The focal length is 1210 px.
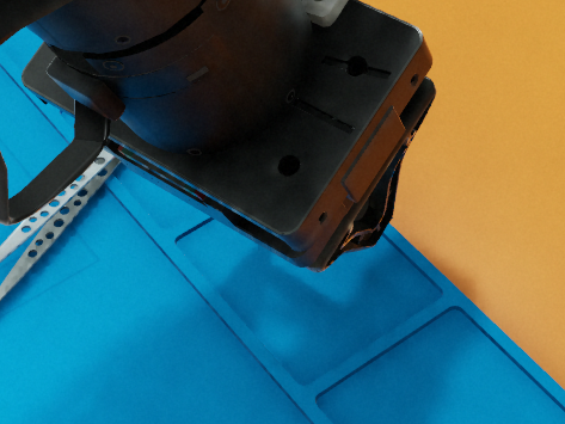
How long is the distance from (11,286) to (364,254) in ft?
0.416

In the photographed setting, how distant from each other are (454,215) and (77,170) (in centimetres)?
19.9

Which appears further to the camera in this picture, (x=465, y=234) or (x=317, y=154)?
(x=465, y=234)

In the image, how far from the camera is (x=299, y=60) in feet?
1.006

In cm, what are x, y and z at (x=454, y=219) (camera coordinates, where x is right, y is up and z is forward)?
(6.3, -0.3, 44.6)

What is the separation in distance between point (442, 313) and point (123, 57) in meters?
0.188

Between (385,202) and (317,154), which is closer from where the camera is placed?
(317,154)

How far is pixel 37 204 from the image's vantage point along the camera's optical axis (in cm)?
27.6

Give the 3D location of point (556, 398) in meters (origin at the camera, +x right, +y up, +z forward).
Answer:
(0.089, -0.060, 0.393)

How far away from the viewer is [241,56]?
0.930 ft

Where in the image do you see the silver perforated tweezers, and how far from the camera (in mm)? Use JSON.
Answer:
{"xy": [20, 269], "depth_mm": 436}

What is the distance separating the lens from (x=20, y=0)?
222 mm

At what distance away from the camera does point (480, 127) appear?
47.3 centimetres

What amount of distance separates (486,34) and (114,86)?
10.24 inches

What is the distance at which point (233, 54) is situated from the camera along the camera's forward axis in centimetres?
28.0

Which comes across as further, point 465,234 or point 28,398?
point 465,234

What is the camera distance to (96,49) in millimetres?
263

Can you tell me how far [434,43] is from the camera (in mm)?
504
